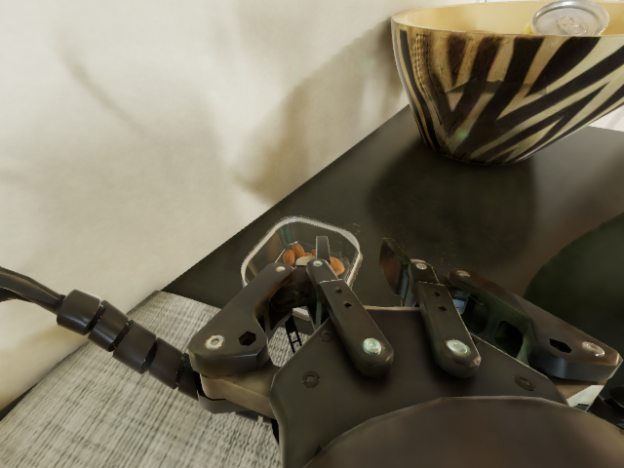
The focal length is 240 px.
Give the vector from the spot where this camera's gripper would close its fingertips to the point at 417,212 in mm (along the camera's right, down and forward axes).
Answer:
(94, -36, 109)

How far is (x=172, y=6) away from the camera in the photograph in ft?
0.475

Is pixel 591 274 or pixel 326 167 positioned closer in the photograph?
pixel 591 274

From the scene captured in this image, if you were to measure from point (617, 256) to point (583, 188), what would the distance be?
0.904 feet

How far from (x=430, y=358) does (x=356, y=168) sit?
30.6 centimetres

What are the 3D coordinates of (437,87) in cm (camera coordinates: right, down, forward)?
(14.2, -16.7, 27.3)

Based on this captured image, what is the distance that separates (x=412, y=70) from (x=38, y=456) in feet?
1.508

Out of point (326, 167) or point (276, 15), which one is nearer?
point (276, 15)

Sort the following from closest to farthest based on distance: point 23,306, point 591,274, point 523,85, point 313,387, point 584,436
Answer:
point 584,436
point 313,387
point 591,274
point 23,306
point 523,85

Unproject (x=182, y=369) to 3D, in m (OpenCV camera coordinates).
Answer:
(-0.051, 0.053, 0.095)

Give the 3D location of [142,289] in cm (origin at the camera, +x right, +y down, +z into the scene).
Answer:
(-14.7, 4.8, 20.8)

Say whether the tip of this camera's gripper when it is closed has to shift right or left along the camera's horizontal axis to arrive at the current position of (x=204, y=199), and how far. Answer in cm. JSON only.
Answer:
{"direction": "left", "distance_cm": 12.6}

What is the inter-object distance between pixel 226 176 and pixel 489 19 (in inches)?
19.48

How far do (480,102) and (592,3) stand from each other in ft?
0.327

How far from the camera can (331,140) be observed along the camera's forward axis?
33.7 centimetres

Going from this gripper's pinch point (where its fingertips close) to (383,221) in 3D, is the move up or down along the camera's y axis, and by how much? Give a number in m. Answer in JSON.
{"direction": "up", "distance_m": 0.024}

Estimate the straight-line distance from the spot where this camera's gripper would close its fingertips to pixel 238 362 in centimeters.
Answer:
11.4

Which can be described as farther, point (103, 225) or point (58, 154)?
point (103, 225)

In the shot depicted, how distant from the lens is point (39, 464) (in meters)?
0.141

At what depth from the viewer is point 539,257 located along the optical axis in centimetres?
22.8

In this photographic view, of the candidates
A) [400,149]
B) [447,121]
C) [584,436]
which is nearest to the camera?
[584,436]

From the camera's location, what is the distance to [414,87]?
30.6cm

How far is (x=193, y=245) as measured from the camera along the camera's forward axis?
0.755ft

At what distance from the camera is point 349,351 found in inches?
2.88

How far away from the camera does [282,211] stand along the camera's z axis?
291 mm

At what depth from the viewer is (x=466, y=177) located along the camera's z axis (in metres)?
0.320

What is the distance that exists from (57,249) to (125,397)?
10.7cm
